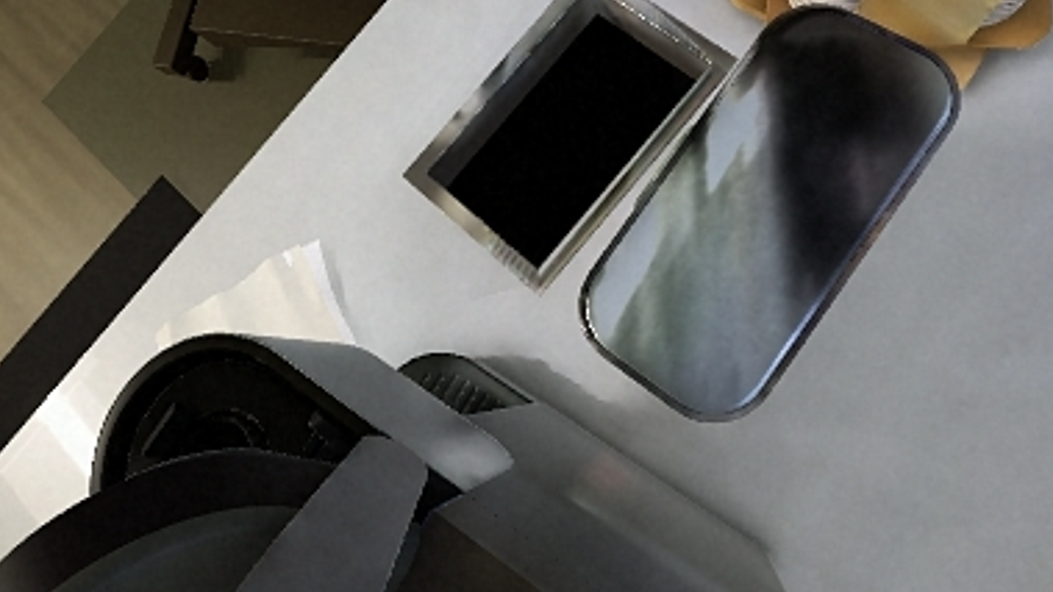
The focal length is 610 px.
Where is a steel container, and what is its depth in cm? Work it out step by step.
Pixel: (695, 259)
Endpoints: (641, 385), (888, 28)
Size in pixels = √((888 − 641)² + (385 − 28)²) = 434 px
Physical size ≈ 23.2 cm
Depth = focal length × physical size / size in pixels = 610 × 23.2 / 434 = 32.6 cm
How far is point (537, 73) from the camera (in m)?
0.642
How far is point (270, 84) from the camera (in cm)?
170.4
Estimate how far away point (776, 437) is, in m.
0.498
